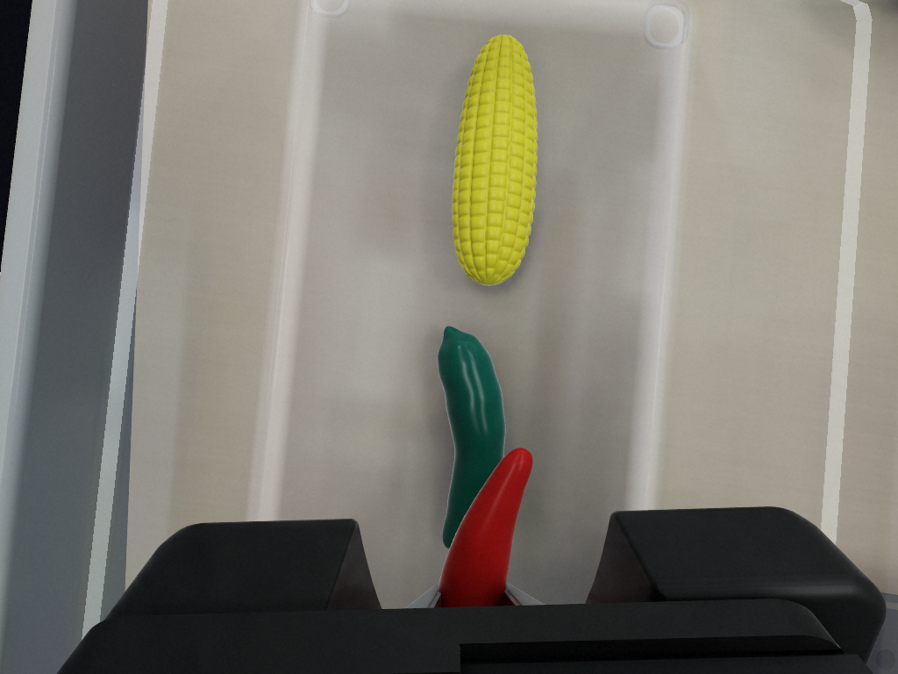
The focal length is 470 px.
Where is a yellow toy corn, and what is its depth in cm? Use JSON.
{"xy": [504, 164], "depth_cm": 15.9}
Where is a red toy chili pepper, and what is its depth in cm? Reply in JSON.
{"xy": [486, 549], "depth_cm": 12.4}
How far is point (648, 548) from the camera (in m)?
0.043
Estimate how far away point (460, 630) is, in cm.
3.5
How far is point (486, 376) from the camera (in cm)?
16.8
